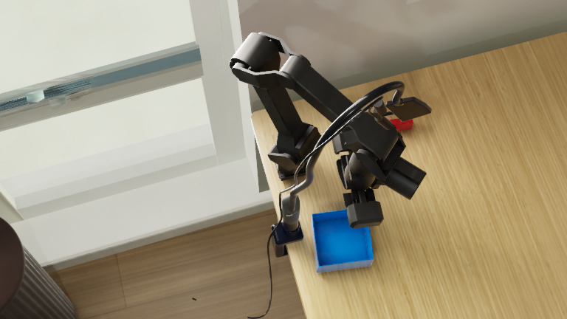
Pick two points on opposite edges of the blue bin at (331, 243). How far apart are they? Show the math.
True span ~ 11.7 cm
Edges: (338, 210), (345, 269)
Span in the image = sqrt((345 - 338)**2 + (269 - 210)**2) = 59 px
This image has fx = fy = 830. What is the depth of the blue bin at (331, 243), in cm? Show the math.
Distance from the camera = focal length * true span / span in the image = 830 * 11.7 / 59 = 164.6 cm
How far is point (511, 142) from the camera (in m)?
1.740
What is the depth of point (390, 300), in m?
1.606
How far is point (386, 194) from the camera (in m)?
1.694
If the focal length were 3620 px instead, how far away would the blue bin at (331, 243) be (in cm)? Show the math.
Distance from the camera = focal length * true span / span in the image = 3620 * 11.7 / 59 = 717.9 cm
